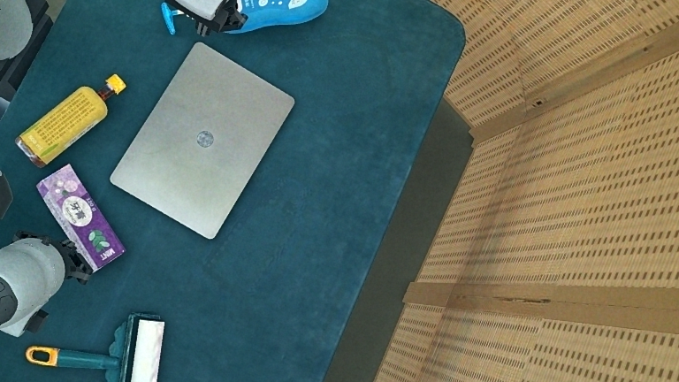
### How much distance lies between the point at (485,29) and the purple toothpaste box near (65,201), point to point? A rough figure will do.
3 ft

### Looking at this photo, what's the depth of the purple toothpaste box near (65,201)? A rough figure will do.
4 ft

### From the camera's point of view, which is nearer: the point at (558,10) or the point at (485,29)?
the point at (558,10)

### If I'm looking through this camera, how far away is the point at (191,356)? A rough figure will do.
5 ft

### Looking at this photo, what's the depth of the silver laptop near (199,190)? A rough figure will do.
5 ft

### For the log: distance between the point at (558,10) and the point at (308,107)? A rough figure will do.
2 ft

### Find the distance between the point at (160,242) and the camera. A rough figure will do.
5 ft

